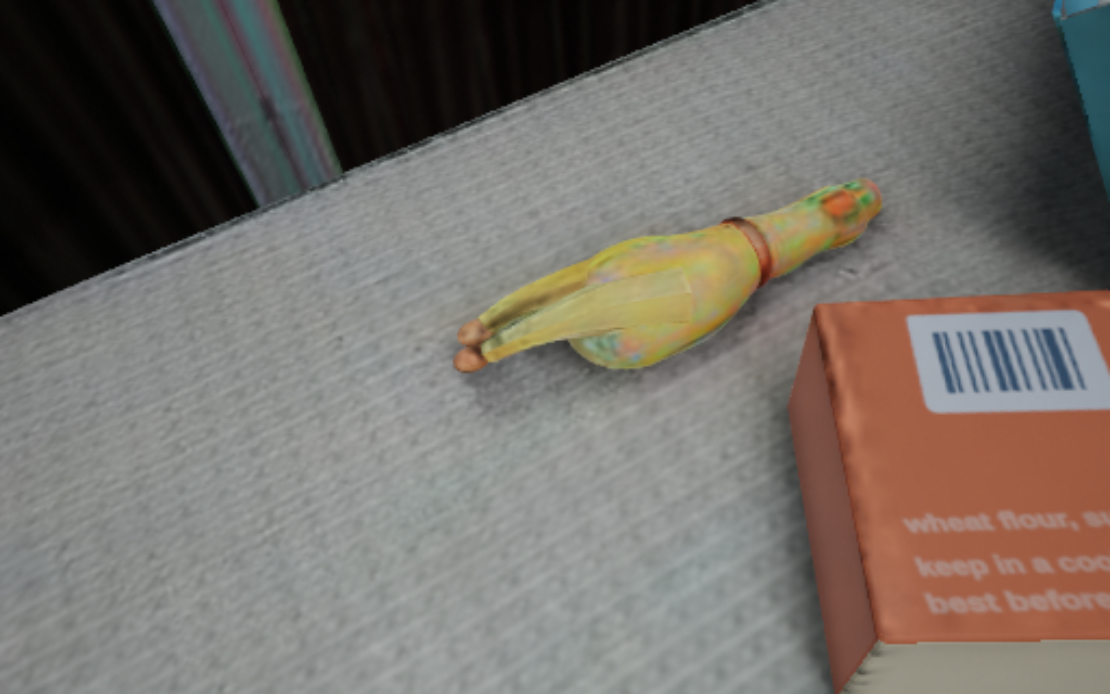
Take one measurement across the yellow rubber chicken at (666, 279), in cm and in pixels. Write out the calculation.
Physical span: about 3.6 cm
Edges: (648, 236), (695, 346)
Span in the image = sqrt((695 - 648)^2 + (346 - 236)^2) = 120 px
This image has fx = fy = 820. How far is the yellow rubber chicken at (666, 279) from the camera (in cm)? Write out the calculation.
Depth = focal length * physical span / span in the image = 820 * 3.6 / 120 = 24.6 cm
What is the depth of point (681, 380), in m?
0.249
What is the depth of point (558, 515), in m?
0.227
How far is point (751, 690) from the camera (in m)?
0.196
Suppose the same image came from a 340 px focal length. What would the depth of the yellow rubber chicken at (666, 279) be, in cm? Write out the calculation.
Depth = focal length * physical span / span in the image = 340 * 3.6 / 120 = 10.2 cm
